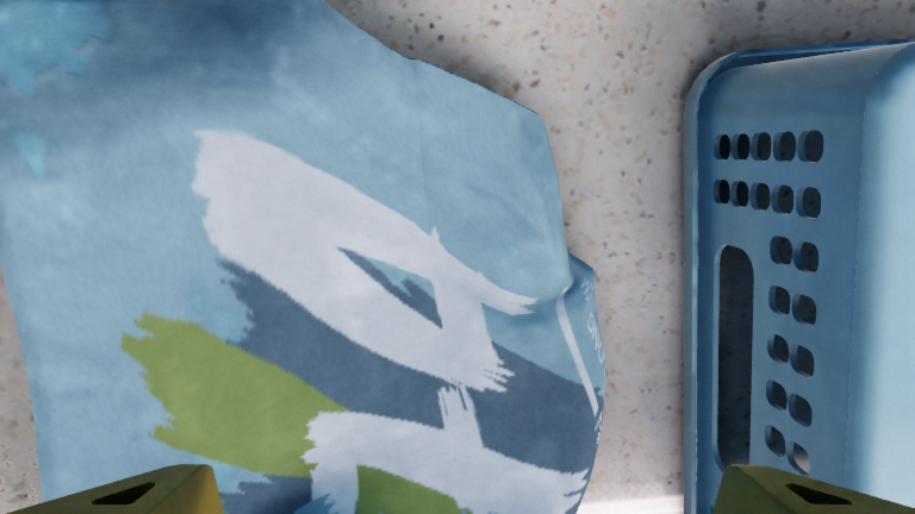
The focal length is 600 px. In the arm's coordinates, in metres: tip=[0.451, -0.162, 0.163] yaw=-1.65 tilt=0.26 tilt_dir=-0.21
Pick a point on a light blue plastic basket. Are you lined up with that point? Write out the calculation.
Light blue plastic basket: at (875, 387)
Where the gripper would land: (453, 318)
Gap right in the image ≈ 0.101 m
Gap up in the image ≈ -0.005 m
Image right, in the arm's axes = (cos(yaw), sin(yaw)) = (cos(-1.65), sin(-1.65)) = (-0.079, -0.997)
Image up, in the arm's axes = (-sin(yaw), cos(yaw)) = (0.997, -0.079)
Move = gap right × image right + gap up × image up = 0.101 × (-0.079, -0.997) + (-0.005) × (0.997, -0.079) = (-0.013, -0.100) m
Target = tip + move = (0.451, -0.162) + (-0.013, -0.100) = (0.438, -0.262) m
Distance to move = √((-0.013)² + (-0.100)²) = 0.101 m
Lined up (within 0.02 m)? 0.101 ≥ 0.02, so no
